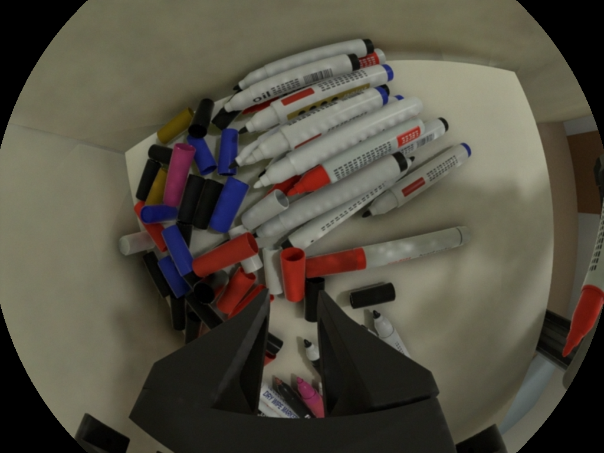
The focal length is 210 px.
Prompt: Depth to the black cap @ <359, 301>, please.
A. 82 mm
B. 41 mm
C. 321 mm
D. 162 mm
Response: D

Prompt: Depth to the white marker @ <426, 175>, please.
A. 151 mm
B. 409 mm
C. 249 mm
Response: A

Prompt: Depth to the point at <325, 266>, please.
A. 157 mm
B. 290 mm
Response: A

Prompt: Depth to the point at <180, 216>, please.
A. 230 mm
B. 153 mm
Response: B

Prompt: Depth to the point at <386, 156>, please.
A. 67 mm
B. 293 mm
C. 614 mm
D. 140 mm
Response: D

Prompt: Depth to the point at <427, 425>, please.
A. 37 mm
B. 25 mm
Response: B

